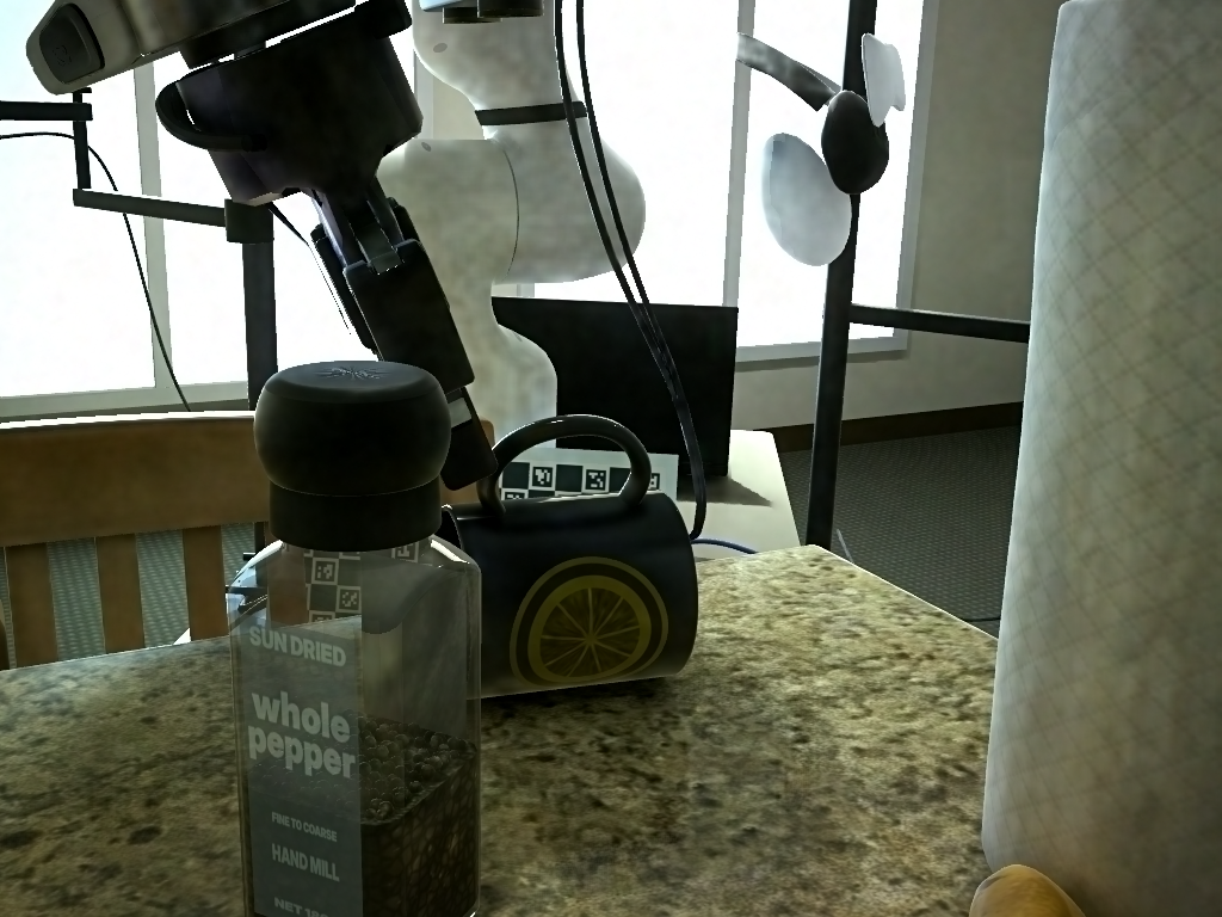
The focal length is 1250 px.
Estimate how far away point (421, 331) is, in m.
0.424
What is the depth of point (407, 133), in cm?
43.7
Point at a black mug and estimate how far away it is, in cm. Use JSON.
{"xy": [635, 570], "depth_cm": 51.8}
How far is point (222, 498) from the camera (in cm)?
71.4
